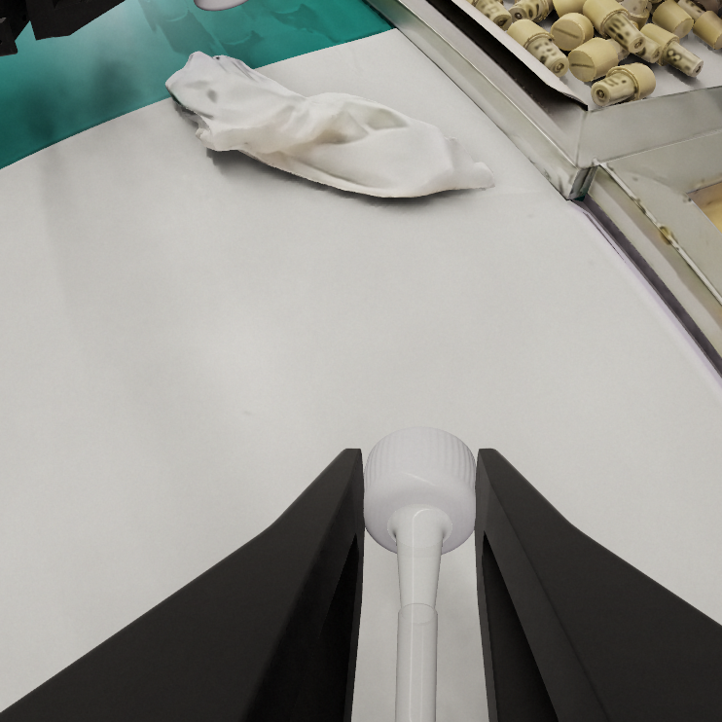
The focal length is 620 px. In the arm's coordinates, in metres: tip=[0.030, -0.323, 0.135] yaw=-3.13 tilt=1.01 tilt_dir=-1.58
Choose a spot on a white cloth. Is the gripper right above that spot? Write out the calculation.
White cloth: pixel (317, 125)
Going straight down, the gripper lands at: (404, 563)
Offset right in the picture ≈ -0.038 m
Offset up in the picture ≈ 0.167 m
Picture right, in the arm's axes = (cos(yaw), sin(yaw)) = (cos(-3.13), sin(-3.13)) = (-1.000, -0.012)
Picture up, in the arm's axes = (-sin(yaw), cos(yaw)) = (0.012, -1.000)
Move = offset right × picture right + offset up × picture up = -0.038 × (-1.000, -0.012) + 0.167 × (0.012, -1.000) = (0.040, -0.167) m
Goal = tip + move = (0.030, -0.323) + (0.040, -0.167) = (0.070, -0.490) m
Length of the move = √(0.040² + (-0.167)²) = 0.172 m
Lined up (within 0.02 m)? 0.172 ≥ 0.02, so no
